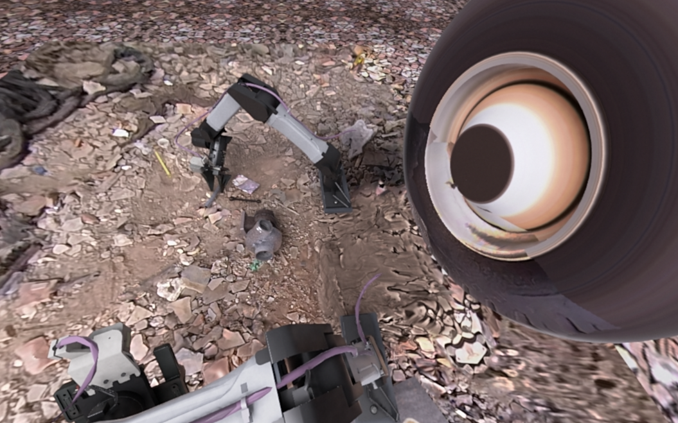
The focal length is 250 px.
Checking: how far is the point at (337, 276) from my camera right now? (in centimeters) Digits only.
76.2

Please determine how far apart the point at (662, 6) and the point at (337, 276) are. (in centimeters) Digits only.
72.5

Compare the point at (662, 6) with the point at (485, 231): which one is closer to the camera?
point at (662, 6)

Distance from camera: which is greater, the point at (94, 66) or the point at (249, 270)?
point at (94, 66)

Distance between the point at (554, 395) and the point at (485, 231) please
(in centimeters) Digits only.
45.5

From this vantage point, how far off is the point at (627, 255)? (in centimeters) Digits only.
39.7

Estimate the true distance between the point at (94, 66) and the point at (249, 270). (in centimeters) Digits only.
171.3

